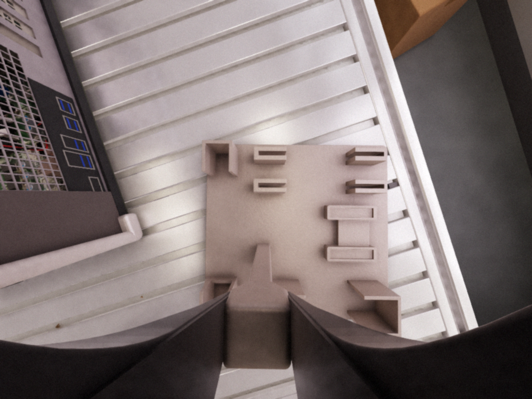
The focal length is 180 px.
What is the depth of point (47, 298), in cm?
24.6
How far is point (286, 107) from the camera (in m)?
0.224
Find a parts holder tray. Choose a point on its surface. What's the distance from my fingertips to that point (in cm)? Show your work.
Where the fingertips would meet: pixel (257, 298), depth ≈ 10.2 cm
Parts holder tray: pixel (302, 221), depth ≈ 21.6 cm
Forward = object depth − fingertip depth = 21.6 − 10.2 = 11.4 cm
Right of the fingertips ≈ 4.9 cm
Down from the fingertips ≈ -3.0 cm
Total distance = √(forward² + right² + down²) = √(11.4² + 4.9² + (-3.0)²) = 12.8 cm
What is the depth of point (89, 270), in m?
0.235
